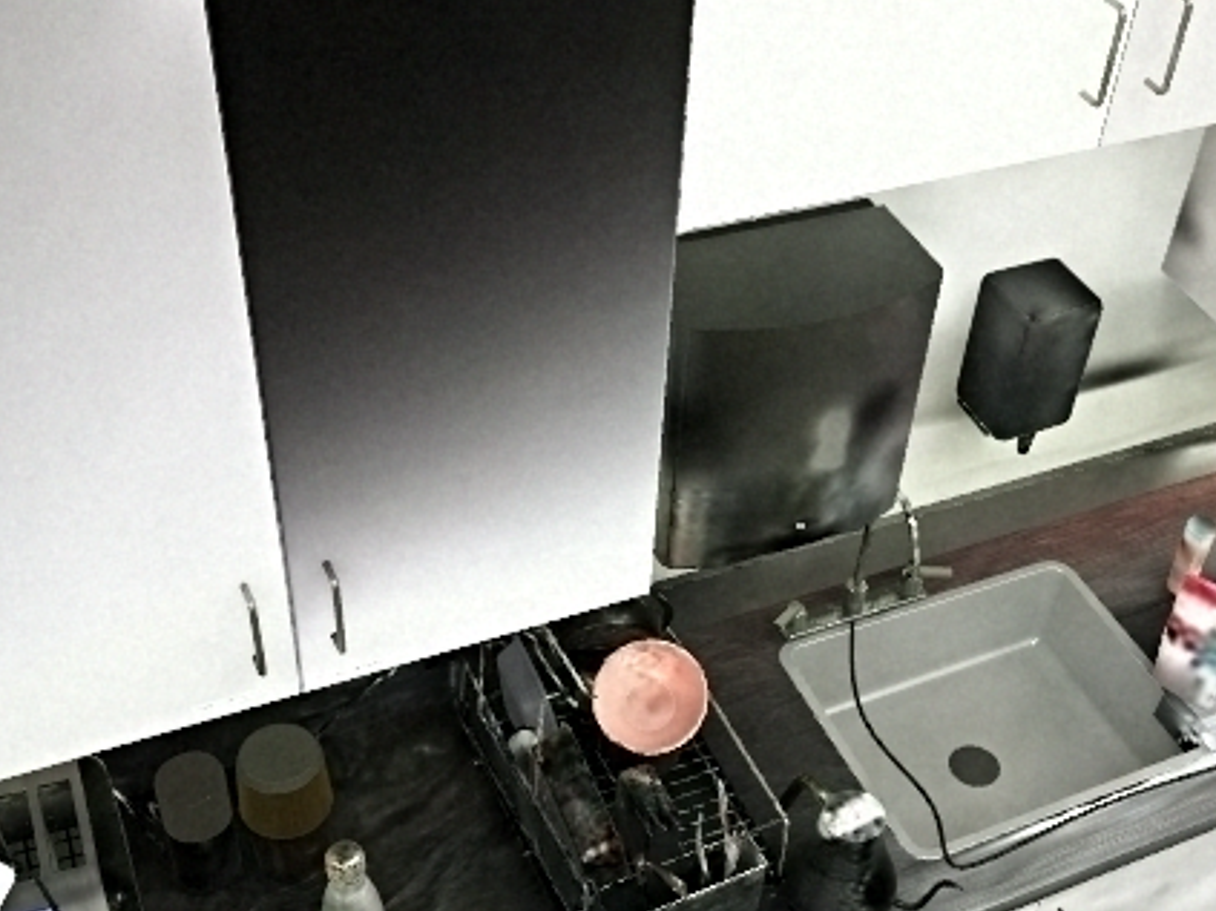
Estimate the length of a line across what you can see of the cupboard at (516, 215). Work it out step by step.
True span ≈ 40.0 cm
Edges: (233, 215), (677, 215)
Apparent span = 677 - 233 = 444 px
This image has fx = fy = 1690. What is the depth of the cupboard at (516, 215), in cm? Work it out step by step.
Depth = focal length × true span / apparent span = 1690 × 40.0 / 444 = 152.3 cm
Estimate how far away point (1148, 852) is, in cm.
231.8
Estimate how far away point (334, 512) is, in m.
1.607
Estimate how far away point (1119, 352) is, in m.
2.554
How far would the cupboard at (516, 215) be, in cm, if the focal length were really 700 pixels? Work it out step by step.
Depth = focal length × true span / apparent span = 700 × 40.0 / 444 = 63.1 cm
